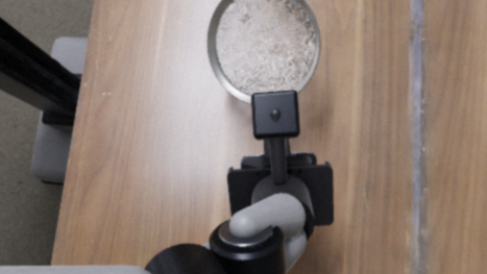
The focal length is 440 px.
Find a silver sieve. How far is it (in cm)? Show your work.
Pixel: (225, 5)
Edges: (211, 17), (315, 68)
Apparent size = √((315 - 211)² + (68 - 17)²) = 116 px
Actual size ≈ 13.9 cm
Distance = focal length × actual size / apparent size = 440 × 13.9 / 116 = 52.7 cm
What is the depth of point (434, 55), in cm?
59.8
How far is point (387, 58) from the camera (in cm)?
60.4
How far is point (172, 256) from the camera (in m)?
0.311
